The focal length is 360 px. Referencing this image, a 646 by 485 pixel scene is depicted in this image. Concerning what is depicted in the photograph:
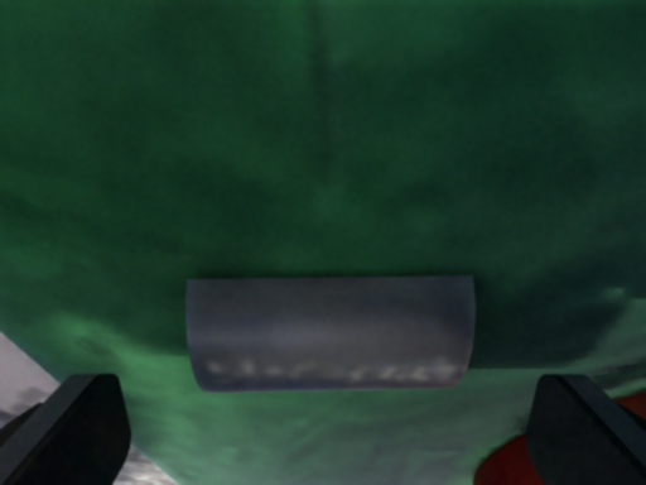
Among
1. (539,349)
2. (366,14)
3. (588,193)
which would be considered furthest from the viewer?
(539,349)

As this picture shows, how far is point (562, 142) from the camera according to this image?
0.214 feet

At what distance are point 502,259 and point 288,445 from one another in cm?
12.1

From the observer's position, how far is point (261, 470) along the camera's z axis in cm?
17.0

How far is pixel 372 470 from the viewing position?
176 mm

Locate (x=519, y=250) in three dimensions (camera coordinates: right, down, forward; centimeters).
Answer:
(4.5, 0.2, 8.3)

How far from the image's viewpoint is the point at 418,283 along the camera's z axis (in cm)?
8.5

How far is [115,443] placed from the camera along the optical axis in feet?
0.237

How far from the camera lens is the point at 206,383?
0.091 metres

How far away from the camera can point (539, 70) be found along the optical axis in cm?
5.7

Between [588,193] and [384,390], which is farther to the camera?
[384,390]

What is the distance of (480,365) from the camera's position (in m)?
0.115

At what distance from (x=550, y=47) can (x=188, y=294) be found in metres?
0.083

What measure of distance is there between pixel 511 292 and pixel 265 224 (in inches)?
2.54

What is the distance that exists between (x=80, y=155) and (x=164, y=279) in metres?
0.033

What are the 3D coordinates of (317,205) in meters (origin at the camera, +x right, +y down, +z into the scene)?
(-0.001, -0.007, 0.073)

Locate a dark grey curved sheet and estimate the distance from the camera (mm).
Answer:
(268, 353), 85 mm

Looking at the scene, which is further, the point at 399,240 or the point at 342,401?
the point at 342,401
